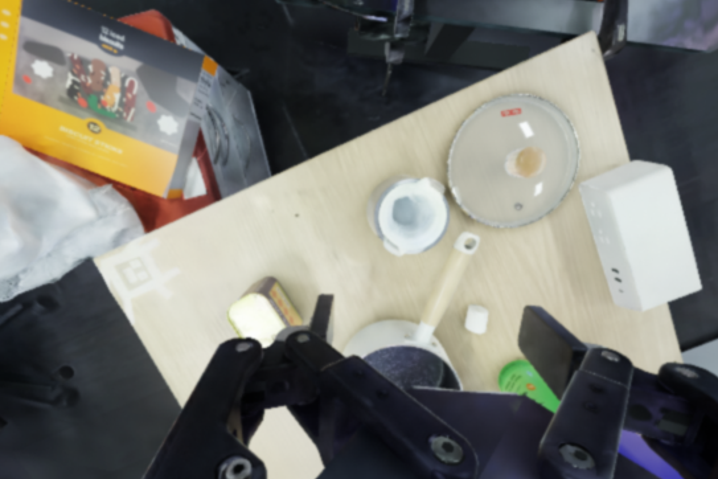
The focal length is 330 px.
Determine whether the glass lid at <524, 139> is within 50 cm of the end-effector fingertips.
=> yes
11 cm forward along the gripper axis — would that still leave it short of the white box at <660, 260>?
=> yes
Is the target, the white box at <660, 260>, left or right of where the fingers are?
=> Right, judging by the image.
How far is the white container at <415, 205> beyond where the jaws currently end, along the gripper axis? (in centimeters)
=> It's 27.3 cm.
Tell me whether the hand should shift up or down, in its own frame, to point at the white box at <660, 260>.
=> It's down.
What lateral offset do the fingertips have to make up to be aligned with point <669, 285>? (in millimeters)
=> 352 mm right to line up with point <669, 285>.
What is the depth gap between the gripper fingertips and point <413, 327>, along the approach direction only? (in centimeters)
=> 26.2 cm along the approach axis.
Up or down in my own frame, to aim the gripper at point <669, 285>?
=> You'd move down.
